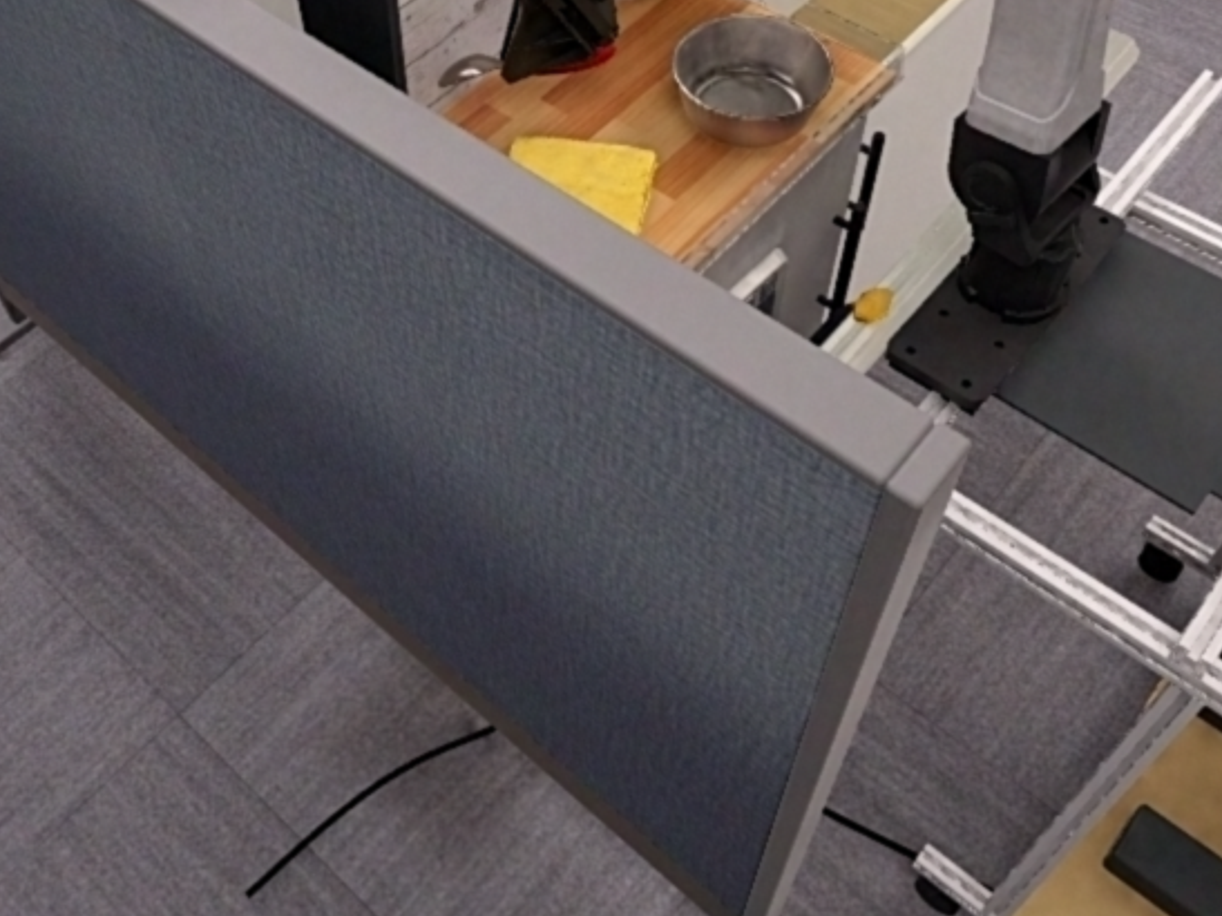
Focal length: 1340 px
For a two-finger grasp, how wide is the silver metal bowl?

0.118 m.

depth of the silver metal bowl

1.067 m.

